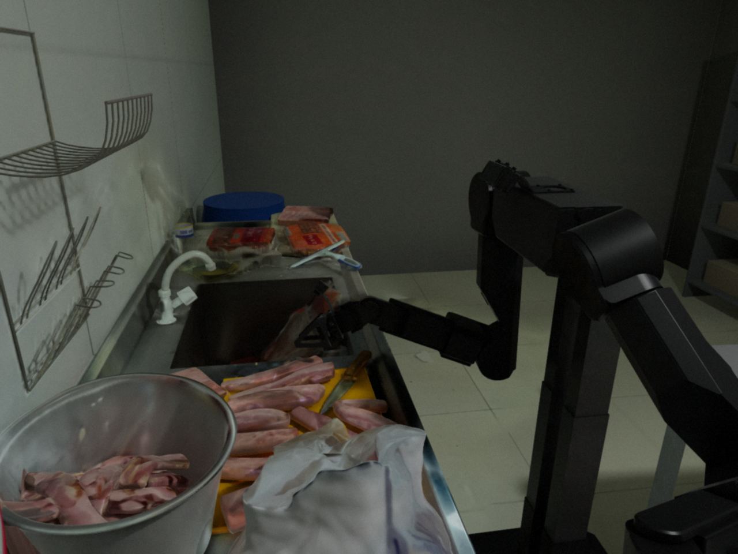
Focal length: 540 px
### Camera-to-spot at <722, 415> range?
67.3 cm

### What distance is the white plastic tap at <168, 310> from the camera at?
144.5 cm

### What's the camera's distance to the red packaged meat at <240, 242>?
192.0 cm

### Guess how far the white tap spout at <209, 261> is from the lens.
145.8 cm

